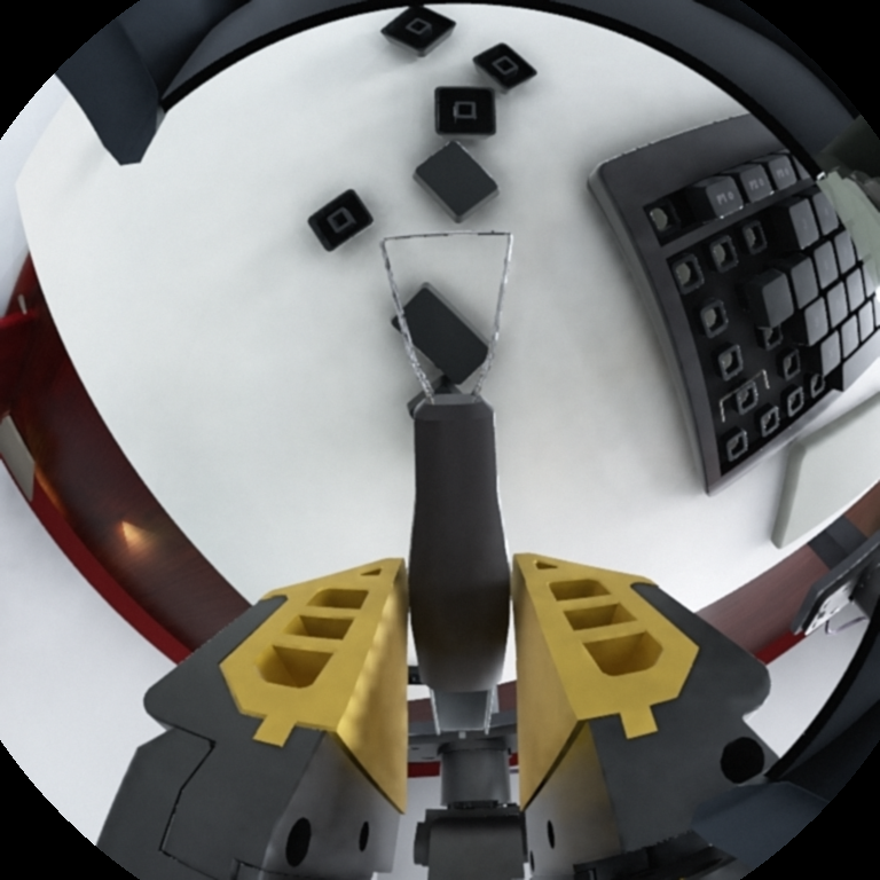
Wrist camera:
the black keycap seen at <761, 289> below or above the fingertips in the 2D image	Above
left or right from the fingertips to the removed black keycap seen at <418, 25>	Left
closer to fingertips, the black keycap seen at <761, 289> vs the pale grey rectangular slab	The black keycap
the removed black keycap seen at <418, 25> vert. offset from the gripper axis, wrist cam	Up 16cm
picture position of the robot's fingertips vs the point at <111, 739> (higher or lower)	Higher
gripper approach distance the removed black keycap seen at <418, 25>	4cm
